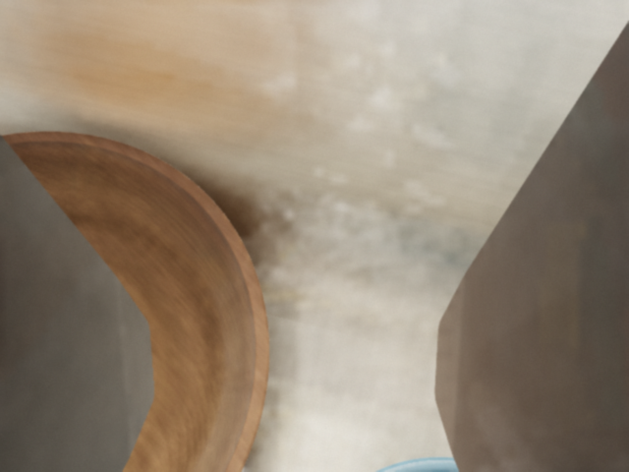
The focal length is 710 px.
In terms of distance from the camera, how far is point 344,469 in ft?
0.94

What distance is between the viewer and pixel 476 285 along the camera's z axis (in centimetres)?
7.6

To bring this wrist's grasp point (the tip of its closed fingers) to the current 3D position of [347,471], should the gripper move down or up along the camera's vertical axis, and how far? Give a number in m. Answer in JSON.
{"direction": "down", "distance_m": 0.077}

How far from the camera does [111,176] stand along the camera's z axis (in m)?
0.29

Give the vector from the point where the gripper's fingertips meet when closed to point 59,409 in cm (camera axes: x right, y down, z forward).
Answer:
(-2.1, -0.1, -3.3)

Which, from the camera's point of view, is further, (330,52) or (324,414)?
(324,414)

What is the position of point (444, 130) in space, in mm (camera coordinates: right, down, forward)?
(42, -34, 229)

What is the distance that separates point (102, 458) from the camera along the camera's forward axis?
7.8 centimetres

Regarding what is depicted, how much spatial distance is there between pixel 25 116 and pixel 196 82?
10.0cm

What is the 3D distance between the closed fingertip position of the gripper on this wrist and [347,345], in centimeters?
20.7

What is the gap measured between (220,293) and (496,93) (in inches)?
5.34

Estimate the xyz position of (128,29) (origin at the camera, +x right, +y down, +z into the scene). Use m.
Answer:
(-0.058, -0.065, 0.223)

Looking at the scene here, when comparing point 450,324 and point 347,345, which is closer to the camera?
point 450,324

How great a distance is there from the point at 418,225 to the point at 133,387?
0.22m

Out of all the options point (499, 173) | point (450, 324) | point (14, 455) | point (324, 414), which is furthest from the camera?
point (324, 414)

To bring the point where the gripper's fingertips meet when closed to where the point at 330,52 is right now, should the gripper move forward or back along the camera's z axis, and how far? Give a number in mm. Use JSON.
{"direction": "forward", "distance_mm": 108}

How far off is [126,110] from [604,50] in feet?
0.56

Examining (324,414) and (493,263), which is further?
(324,414)

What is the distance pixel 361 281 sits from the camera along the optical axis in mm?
308

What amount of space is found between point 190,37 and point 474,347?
16.9 cm

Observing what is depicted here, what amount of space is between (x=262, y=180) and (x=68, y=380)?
0.755ft

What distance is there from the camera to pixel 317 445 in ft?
0.95

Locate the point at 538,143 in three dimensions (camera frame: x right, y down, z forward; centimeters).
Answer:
(7.0, -2.9, 22.3)

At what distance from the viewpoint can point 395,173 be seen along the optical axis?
0.863 feet

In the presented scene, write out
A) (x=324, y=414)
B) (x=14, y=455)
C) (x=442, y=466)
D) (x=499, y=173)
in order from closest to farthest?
(x=14, y=455), (x=442, y=466), (x=499, y=173), (x=324, y=414)

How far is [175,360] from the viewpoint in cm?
29.5

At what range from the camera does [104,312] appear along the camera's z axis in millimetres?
78
